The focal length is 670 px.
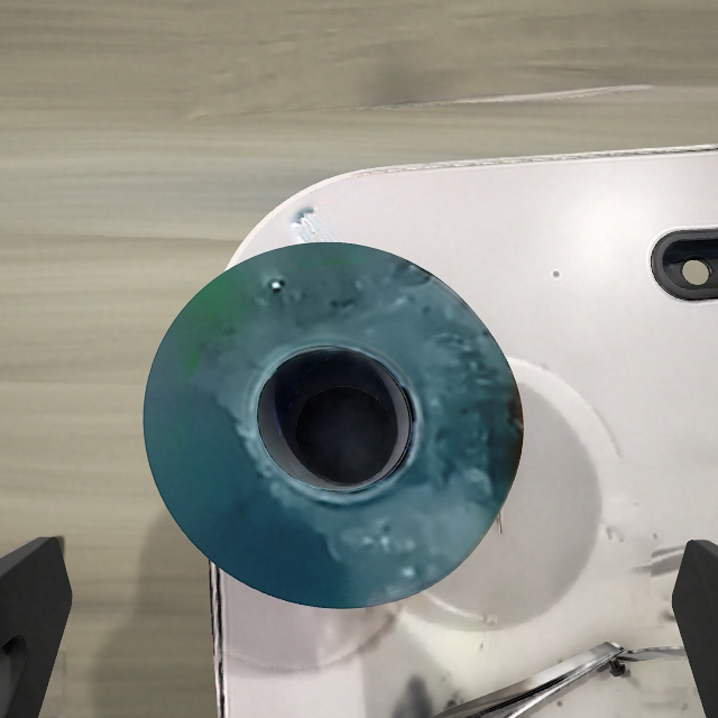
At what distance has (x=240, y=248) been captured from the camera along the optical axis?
22.2 centimetres

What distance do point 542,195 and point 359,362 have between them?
0.108 metres

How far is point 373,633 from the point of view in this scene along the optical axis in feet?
0.653

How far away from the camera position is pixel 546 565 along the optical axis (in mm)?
203

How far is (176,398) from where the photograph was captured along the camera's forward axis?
141 millimetres

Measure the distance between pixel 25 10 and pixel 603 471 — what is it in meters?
0.547

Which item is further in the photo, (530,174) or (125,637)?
(125,637)

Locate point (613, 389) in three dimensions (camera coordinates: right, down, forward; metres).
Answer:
(0.081, 0.010, 0.214)

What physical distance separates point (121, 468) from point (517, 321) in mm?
327

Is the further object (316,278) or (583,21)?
(583,21)

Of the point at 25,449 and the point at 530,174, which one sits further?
the point at 25,449

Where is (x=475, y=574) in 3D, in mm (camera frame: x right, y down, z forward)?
(35, 65, 203)

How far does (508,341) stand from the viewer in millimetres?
217

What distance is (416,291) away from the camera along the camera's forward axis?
14.7 cm

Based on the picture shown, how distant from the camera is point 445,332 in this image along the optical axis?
0.476ft

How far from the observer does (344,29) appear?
0.519 m

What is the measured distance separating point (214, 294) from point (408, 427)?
0.051 metres
